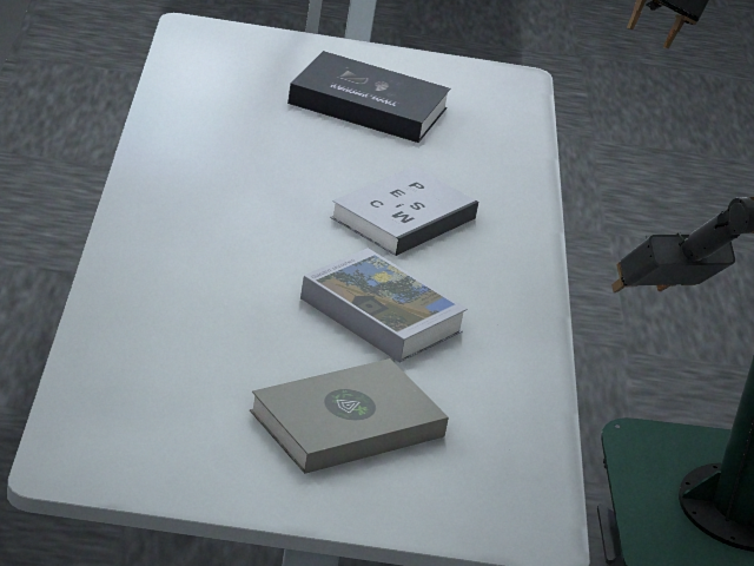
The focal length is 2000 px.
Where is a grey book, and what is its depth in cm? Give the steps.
Location: (317, 409)
Endpoints: (270, 434), (428, 396)
Apparent size = √((428 - 270)² + (434 - 396)²) = 163 px
Real size ≈ 24.7 cm
Distance = focal length · real size / apparent size = 2000 · 24.7 / 163 = 303.1 cm
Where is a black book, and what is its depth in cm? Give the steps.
Location: (348, 91)
Endpoints: (298, 75), (439, 117)
Apparent size = √((439 - 298)² + (117 - 75)²) = 147 px
Real size ≈ 27.8 cm
Distance = focal length · real size / apparent size = 2000 · 27.8 / 147 = 378.2 cm
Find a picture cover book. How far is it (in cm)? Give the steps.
Location: (401, 334)
Endpoints: (322, 267), (443, 341)
Apparent size = √((443 - 322)² + (341 - 267)²) = 142 px
Real size ≈ 23.0 cm
Distance = focal length · real size / apparent size = 2000 · 23.0 / 142 = 323.9 cm
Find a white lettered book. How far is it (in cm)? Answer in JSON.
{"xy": [381, 208], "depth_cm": 340.7}
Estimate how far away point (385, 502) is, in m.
2.775
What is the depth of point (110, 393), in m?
2.898
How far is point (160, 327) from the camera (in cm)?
306.3
